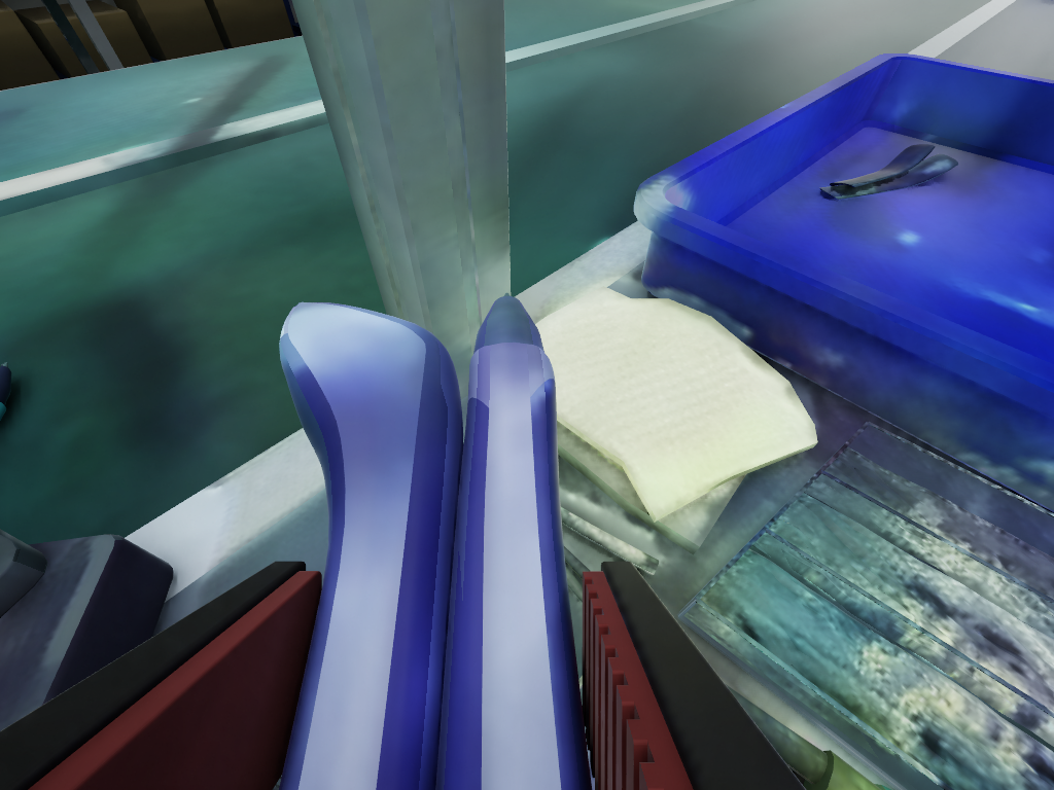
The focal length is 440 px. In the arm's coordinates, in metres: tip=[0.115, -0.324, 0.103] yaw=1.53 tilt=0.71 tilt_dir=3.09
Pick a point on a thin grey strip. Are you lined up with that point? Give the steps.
Thin grey strip: pixel (627, 550)
Spot straight below the gripper: (456, 653)
Gap right in the image ≈ 0.052 m
Gap up in the image ≈ 0.052 m
Image right, in the arm's axes = (cos(yaw), sin(yaw)) = (cos(1.53), sin(1.53)) = (0.041, 0.999)
Image up, in the arm's axes = (-sin(yaw), cos(yaw)) = (-0.999, 0.041)
Move = gap right × image right + gap up × image up = 0.052 × (0.041, 0.999) + 0.052 × (-0.999, 0.041) = (-0.050, 0.054) m
Target = tip + move = (0.115, -0.324) + (-0.050, 0.054) = (0.065, -0.270) m
Distance to move = √((-0.050)² + 0.054²) = 0.074 m
Lined up (within 0.02 m)? 0.074 ≥ 0.02, so no
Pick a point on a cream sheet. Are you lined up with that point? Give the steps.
Cream sheet: pixel (602, 349)
Spot straight below the gripper: (456, 653)
Gap right in the image ≈ 0.052 m
Gap up in the image ≈ 0.154 m
Image right, in the arm's axes = (cos(yaw), sin(yaw)) = (cos(1.53), sin(1.53)) = (0.041, 0.999)
Image up, in the arm's axes = (-sin(yaw), cos(yaw)) = (-0.999, 0.041)
Move = gap right × image right + gap up × image up = 0.052 × (0.041, 0.999) + 0.154 × (-0.999, 0.041) = (-0.152, 0.058) m
Target = tip + move = (0.115, -0.324) + (-0.152, 0.058) = (-0.037, -0.266) m
Distance to move = √((-0.152)² + 0.058²) = 0.163 m
Lined up (within 0.02 m)? 0.163 ≥ 0.02, so no
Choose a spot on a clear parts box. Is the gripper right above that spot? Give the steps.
Clear parts box: pixel (880, 621)
Spot straight below the gripper: (456, 653)
Gap right in the image ≈ 0.134 m
Gap up in the image ≈ 0.025 m
Image right, in the arm's axes = (cos(yaw), sin(yaw)) = (cos(1.53), sin(1.53)) = (0.041, 0.999)
Image up, in the arm's axes = (-sin(yaw), cos(yaw)) = (-0.999, 0.041)
Move = gap right × image right + gap up × image up = 0.134 × (0.041, 0.999) + 0.025 × (-0.999, 0.041) = (-0.019, 0.135) m
Target = tip + move = (0.115, -0.324) + (-0.019, 0.135) = (0.096, -0.189) m
Distance to move = √((-0.019)² + 0.135²) = 0.136 m
Lined up (within 0.02 m)? 0.136 ≥ 0.02, so no
